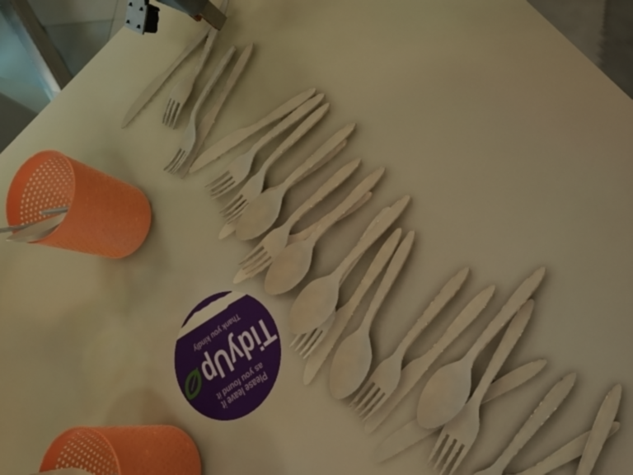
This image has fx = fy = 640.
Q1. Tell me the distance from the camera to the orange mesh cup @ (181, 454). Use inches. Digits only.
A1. 22.1

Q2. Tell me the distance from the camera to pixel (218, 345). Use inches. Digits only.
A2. 23.7

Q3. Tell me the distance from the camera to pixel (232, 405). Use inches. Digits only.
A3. 22.9

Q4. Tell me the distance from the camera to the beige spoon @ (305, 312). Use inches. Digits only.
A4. 21.7

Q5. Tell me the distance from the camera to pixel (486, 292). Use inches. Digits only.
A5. 19.6

